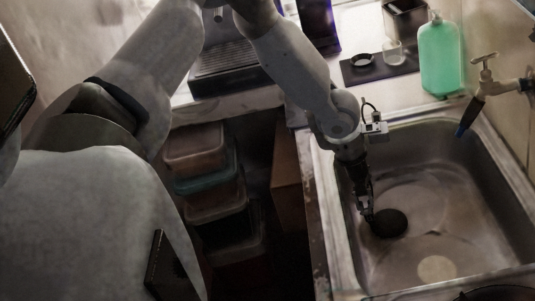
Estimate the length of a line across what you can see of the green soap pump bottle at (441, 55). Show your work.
Actual size ≈ 10.1 cm
Edge pixels: (419, 58), (460, 54)
Size in the image = √((460 − 419)² + (58 − 54)²) = 41 px
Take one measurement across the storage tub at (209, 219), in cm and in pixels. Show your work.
Actual size ≈ 21.6 cm
Edge pixels: (184, 217), (248, 199)
Size in the image = √((248 − 184)² + (217 − 199)²) = 66 px
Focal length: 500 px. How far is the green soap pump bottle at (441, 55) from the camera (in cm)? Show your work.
Depth = focal length × actual size / size in the image = 500 × 10.1 / 41 = 123.2 cm
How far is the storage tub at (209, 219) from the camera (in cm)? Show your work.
Depth = focal length × actual size / size in the image = 500 × 21.6 / 66 = 163.6 cm
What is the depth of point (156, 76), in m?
0.627
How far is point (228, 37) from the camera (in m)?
1.663
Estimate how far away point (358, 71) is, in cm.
149.0
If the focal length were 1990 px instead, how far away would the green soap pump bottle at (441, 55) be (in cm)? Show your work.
Depth = focal length × actual size / size in the image = 1990 × 10.1 / 41 = 490.2 cm
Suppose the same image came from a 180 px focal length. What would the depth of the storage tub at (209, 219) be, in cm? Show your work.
Depth = focal length × actual size / size in the image = 180 × 21.6 / 66 = 58.9 cm
